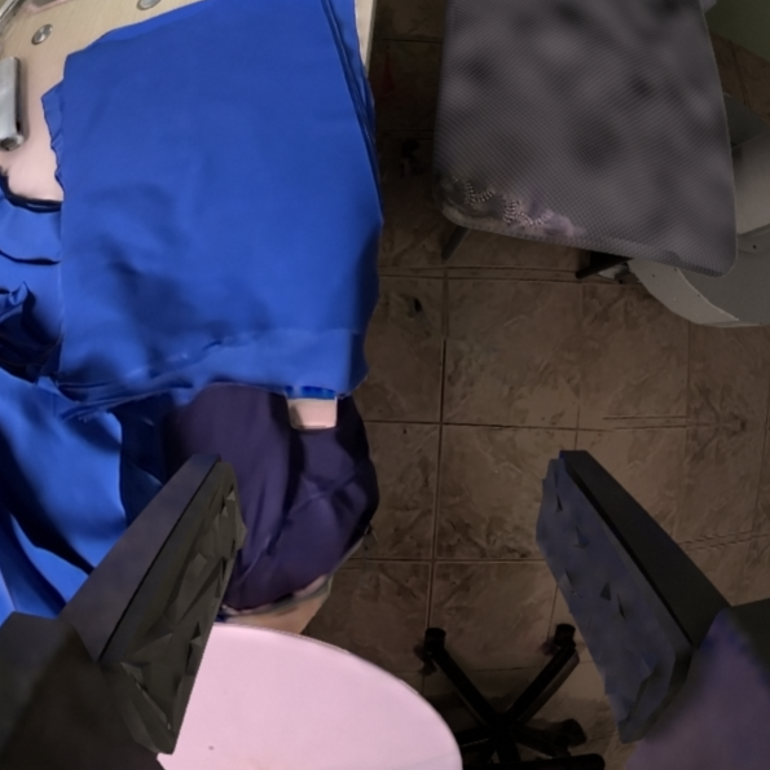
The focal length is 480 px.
> Camera distance of the spot at (166, 96)? Use centimetres. Just the number.
24.6
> For the gripper to line up with the spot at (187, 289), what vertical move in the gripper frame is needed? Use centimetres.
up: 1.4
> Teleop check: in the wrist view, should I jog up or down to line up with the spot at (166, 96), and how far? Use centimetres.
up: 16.2
> Forward distance along the gripper's axis, fingertips to the spot at (187, 289)? Use centimetres. Just the number.
22.7
> Looking at the image, how far left or right of the fingertips is the spot at (166, 96)? Use centimetres.
left: 15.6
> Find the left/right offset of the spot at (187, 289) relative to the tips of the gripper. Use centimetres.
left: 12.3
